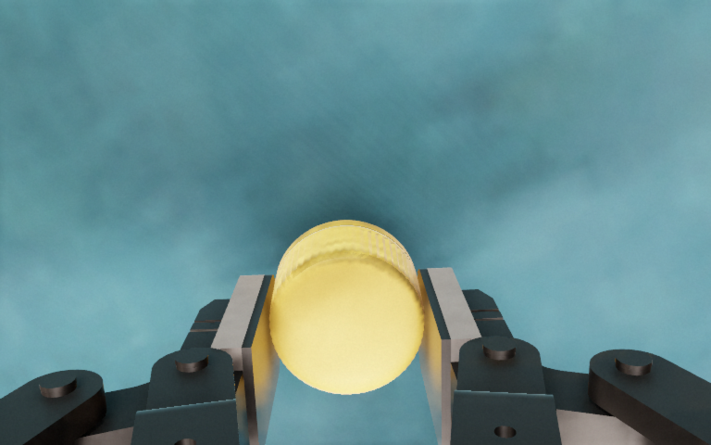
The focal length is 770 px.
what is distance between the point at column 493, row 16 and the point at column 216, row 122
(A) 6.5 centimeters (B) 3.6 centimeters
A
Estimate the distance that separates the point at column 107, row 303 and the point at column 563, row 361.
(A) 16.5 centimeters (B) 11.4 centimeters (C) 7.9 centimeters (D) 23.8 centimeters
B
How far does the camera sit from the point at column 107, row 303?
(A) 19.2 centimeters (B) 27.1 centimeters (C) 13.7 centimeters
A
